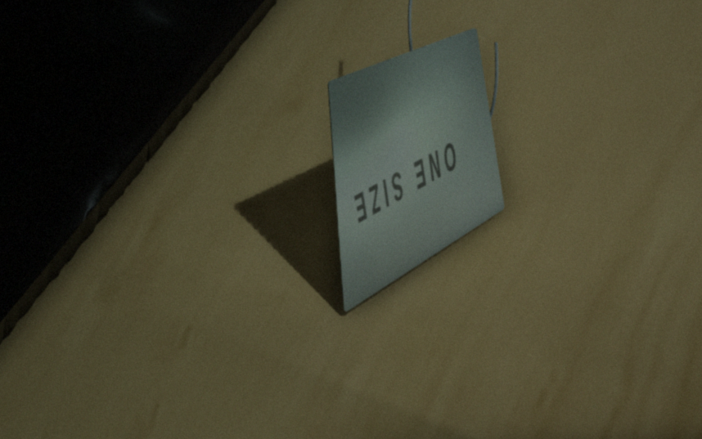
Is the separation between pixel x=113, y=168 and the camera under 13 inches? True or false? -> False.
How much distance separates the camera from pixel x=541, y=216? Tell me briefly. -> The camera is 26.0 inches from pixel x=541, y=216.
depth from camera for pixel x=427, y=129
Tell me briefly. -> Roughly 24.9 inches.
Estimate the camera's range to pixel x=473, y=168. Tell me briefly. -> Maybe 25.5 inches.
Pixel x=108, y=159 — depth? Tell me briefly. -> The camera is 25.7 inches from pixel x=108, y=159.
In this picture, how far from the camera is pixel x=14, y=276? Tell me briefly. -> It's 25.0 inches away.
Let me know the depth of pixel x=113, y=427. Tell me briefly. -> Estimated at 24.6 inches.
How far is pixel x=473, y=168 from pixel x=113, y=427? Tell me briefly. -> About 5.1 inches, straight-line.
